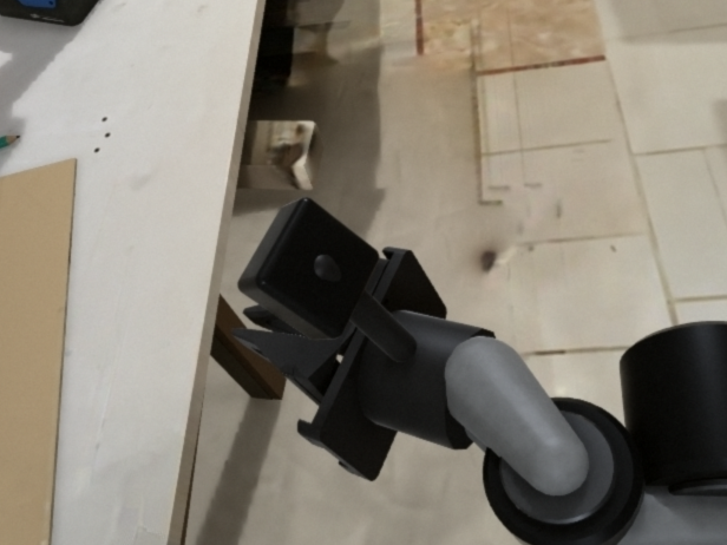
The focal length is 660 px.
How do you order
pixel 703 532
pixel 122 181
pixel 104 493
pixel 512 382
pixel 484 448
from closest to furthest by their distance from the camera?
pixel 703 532 < pixel 512 382 < pixel 484 448 < pixel 104 493 < pixel 122 181

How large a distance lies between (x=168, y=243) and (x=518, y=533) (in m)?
0.37

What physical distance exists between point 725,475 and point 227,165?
1.413 feet

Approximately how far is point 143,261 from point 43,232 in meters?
0.10

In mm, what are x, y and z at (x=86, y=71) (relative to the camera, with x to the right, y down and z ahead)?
(-266, -193, 639)

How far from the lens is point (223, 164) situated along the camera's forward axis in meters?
0.55

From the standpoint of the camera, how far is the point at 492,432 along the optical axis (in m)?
0.25

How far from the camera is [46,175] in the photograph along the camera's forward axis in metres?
0.57

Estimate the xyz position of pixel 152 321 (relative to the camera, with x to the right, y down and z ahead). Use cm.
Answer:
(-15.4, 3.6, 48.6)

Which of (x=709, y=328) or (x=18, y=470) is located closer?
(x=709, y=328)

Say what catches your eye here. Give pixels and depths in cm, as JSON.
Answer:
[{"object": "black battery pack", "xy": [80, 6], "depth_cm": 67.0}]

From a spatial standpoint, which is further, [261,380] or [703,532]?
[261,380]

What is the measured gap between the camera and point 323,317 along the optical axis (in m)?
0.25

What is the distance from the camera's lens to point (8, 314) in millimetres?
508

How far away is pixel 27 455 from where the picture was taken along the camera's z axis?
1.466ft

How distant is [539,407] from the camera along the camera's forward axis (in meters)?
0.25

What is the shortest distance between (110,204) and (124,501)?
24.6cm

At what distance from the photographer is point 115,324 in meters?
0.49
